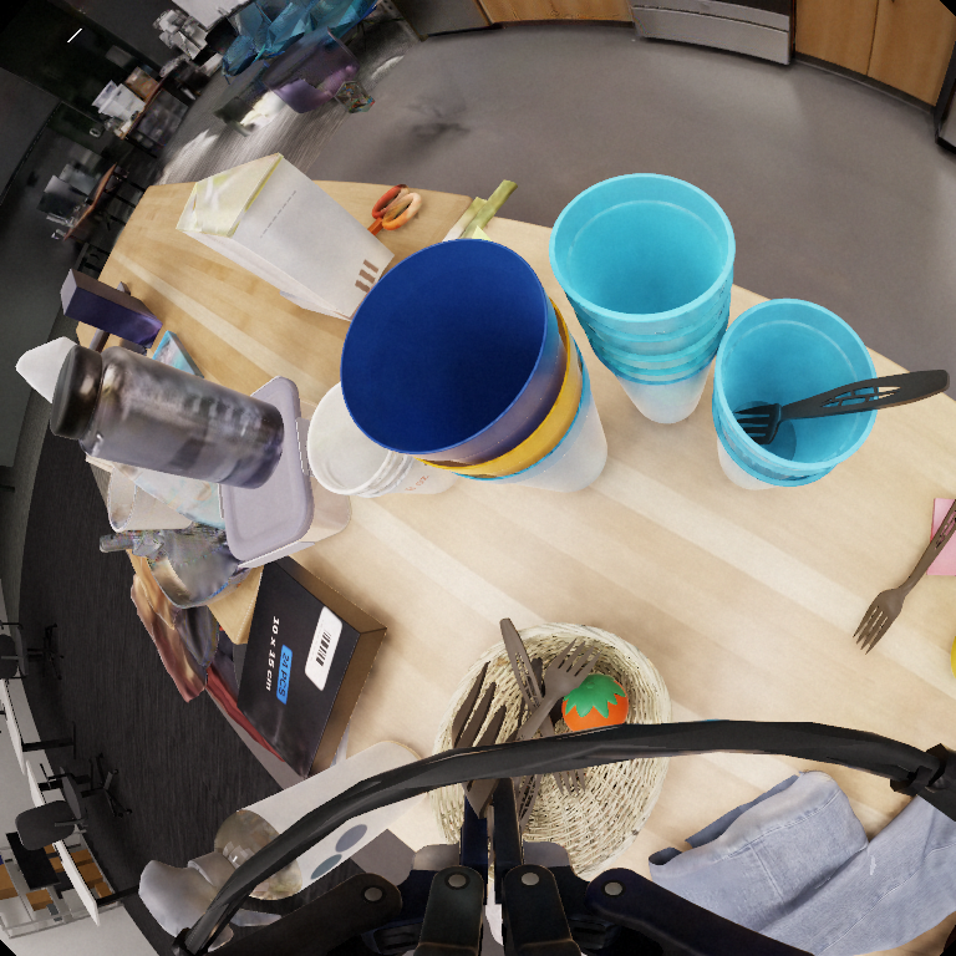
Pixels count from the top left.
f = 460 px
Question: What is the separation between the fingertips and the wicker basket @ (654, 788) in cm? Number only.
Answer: 18.1

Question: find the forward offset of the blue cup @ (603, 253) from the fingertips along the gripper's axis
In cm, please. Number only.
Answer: 9.6

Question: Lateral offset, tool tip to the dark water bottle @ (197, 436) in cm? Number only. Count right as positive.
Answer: -21.7

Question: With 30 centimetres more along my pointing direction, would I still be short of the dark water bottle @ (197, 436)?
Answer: No

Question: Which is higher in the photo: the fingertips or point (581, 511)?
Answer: Point (581, 511)

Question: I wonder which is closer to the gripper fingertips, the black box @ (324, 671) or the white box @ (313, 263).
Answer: black box

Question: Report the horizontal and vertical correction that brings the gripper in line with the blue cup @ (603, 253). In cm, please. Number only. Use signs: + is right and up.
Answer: 5.8, 20.5

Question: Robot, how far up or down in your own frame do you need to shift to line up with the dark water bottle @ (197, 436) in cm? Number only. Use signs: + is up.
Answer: 11.9

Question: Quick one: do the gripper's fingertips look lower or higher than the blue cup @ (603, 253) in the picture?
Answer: Lower

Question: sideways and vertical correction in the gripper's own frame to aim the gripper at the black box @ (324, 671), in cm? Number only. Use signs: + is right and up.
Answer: -13.4, -8.0

